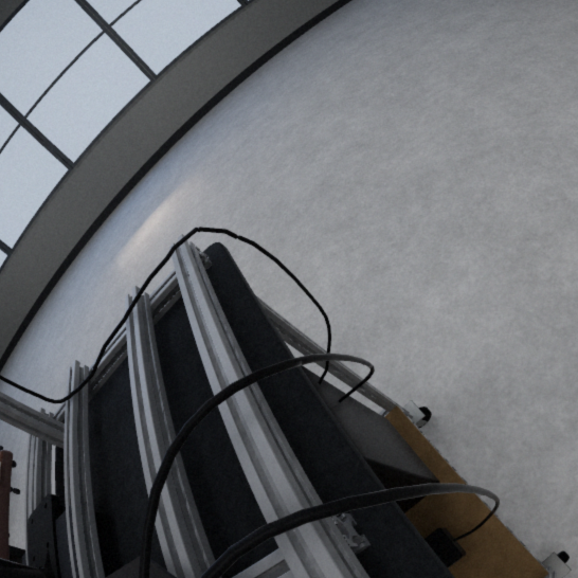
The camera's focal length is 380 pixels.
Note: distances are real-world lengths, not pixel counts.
Query: So how far is the spot at pixel 299,491 from the spot at pixel 382,456?
Result: Roughly 29.3 cm
Query: So how far is the spot at pixel 210,391 from the spot at pixel 248,468?
Result: Roughly 11.2 cm
Query: So how far is the spot at pixel 505,571 from the spot at pixel 247,432?
Result: Roughly 49.9 cm
